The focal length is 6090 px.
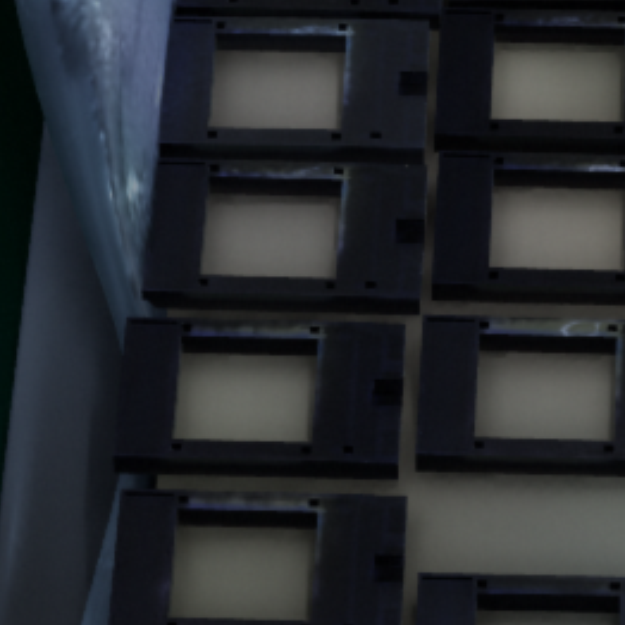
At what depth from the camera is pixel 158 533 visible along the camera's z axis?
1.689 metres

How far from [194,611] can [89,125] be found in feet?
0.556

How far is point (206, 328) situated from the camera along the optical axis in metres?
1.737

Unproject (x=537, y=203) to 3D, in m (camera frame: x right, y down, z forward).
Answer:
(0.066, -0.032, 1.778)

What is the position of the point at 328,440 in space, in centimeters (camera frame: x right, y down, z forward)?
(0.4, 3.6, 170.8)

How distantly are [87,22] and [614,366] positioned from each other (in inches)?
7.54

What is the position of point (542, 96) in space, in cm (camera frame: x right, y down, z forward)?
(6.8, -6.4, 180.7)

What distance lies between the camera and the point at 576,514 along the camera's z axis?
1.700 metres

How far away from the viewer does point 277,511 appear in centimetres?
169.2

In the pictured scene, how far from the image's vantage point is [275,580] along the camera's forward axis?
5.532ft

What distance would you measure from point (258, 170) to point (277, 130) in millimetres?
17

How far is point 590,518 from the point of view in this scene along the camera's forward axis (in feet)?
5.573

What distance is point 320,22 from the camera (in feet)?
5.963

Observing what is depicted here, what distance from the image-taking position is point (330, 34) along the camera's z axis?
1814 millimetres

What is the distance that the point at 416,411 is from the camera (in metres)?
1.726
